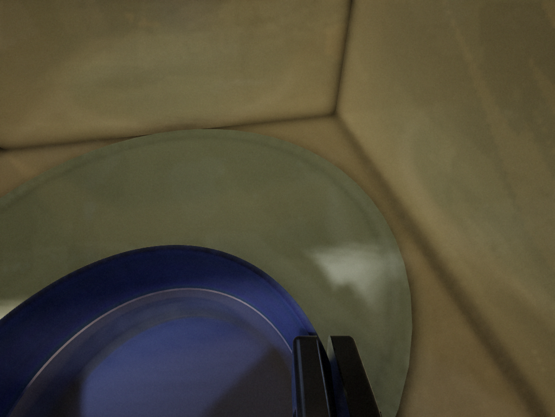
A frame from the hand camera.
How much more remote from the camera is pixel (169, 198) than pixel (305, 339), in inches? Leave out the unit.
6.3

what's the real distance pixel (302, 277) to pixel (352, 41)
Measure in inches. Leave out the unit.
9.1

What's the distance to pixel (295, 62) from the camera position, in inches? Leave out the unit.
11.6

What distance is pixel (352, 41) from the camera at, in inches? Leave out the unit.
10.9

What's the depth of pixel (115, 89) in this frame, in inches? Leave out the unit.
11.0

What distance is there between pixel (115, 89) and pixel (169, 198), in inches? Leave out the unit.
5.3

